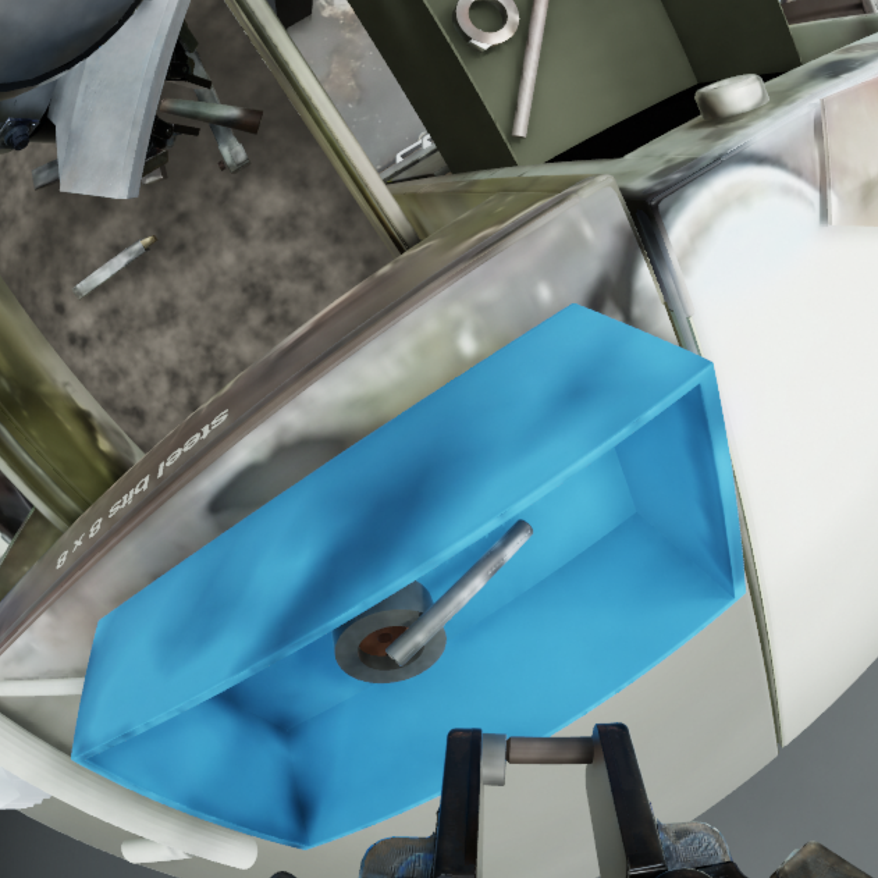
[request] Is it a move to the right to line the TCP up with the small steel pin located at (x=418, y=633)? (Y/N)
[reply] N
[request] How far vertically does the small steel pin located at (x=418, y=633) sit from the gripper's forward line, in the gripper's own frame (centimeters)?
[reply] Up: 0.7 cm
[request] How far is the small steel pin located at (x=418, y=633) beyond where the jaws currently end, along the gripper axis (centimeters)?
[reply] 3.5 cm
